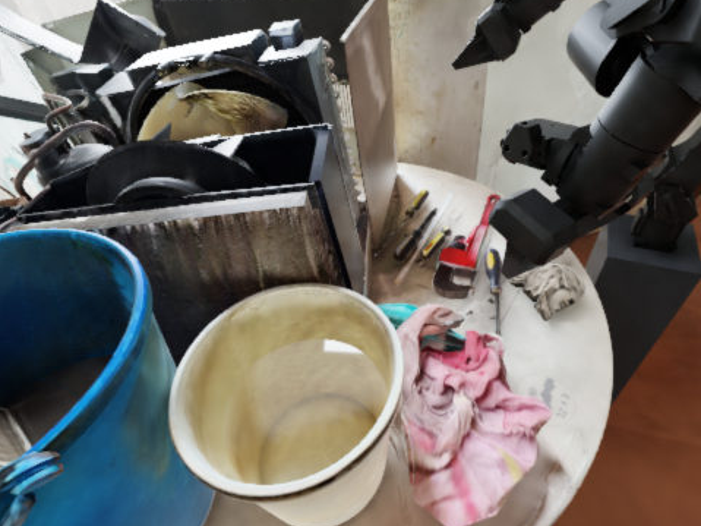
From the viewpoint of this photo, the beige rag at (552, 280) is 0.578 m away.
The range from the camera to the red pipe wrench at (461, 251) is 0.675 m.
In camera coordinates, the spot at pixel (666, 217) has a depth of 0.609 m.
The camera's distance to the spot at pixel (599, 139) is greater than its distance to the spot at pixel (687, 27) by 0.081 m.
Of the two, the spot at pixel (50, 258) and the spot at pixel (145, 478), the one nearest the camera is the spot at pixel (145, 478).
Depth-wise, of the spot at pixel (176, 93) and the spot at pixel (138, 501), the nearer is the spot at pixel (138, 501).
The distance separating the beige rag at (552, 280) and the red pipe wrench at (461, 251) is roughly 0.153 m.
